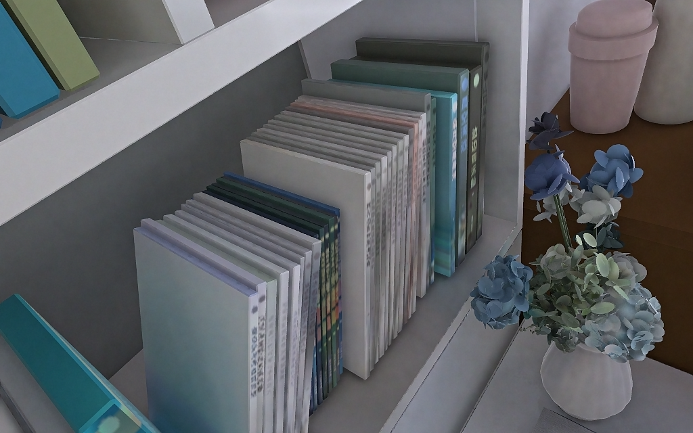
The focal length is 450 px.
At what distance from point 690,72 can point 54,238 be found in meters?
0.77

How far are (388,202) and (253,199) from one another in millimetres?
133

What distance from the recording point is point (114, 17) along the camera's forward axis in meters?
0.20

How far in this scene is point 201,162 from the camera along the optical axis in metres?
0.57

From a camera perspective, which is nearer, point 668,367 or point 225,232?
point 225,232

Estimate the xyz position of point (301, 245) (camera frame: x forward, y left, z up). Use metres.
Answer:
(0.359, 0.036, -0.023)

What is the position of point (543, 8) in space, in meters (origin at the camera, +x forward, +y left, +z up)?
(0.589, -0.256, 0.271)

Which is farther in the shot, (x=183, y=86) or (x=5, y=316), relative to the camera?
(x=5, y=316)

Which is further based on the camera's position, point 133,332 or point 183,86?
point 133,332

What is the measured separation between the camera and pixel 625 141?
2.030ft

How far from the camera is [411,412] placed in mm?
479

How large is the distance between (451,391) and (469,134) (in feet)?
1.04

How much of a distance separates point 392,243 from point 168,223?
0.699 feet

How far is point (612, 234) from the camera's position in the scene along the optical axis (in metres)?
0.49

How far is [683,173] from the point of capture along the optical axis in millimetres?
549

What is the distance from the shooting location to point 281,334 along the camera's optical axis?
1.152ft

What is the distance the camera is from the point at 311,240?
1.169ft
